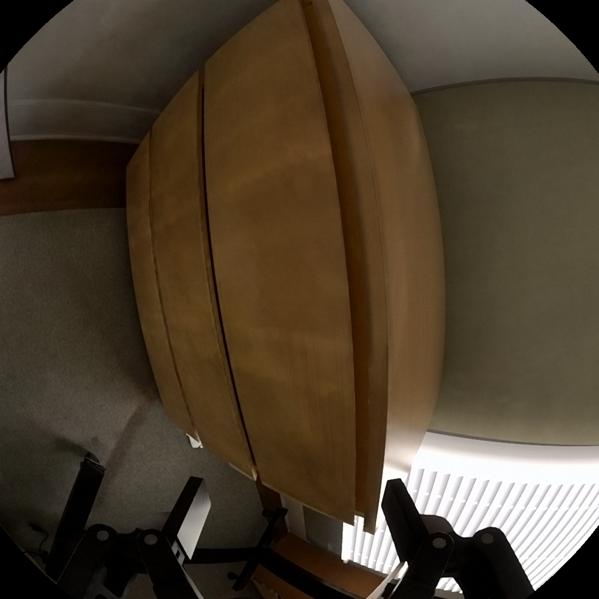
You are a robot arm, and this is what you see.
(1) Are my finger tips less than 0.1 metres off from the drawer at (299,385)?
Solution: Nope
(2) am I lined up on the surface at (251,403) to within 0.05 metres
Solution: Nope
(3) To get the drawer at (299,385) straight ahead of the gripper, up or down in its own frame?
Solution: Down
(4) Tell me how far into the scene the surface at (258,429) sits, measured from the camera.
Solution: 0.377 metres
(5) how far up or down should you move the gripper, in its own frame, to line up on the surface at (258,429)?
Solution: Down: 0.139 metres
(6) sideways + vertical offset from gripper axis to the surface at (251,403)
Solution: Left: 0.071 metres; down: 0.087 metres
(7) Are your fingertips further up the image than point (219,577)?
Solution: Yep
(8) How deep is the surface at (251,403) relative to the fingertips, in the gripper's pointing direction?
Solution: 0.253 metres
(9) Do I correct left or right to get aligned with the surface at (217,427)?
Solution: Left
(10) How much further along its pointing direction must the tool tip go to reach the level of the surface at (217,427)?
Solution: 0.345 metres
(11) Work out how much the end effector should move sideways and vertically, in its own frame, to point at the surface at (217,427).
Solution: Left: 0.167 metres; down: 0.199 metres
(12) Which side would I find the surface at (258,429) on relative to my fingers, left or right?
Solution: Left
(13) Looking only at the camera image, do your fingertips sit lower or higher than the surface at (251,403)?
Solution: Lower
